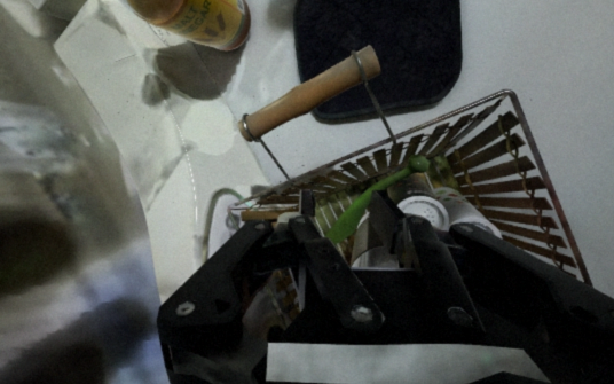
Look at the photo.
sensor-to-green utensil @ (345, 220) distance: 0.326 m
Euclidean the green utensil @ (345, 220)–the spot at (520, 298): 0.219 m
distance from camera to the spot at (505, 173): 0.231 m
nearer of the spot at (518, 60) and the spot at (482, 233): the spot at (482, 233)
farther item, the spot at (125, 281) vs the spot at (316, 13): the spot at (125, 281)
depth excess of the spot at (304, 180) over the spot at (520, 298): 0.233 m
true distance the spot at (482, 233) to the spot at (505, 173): 0.148 m
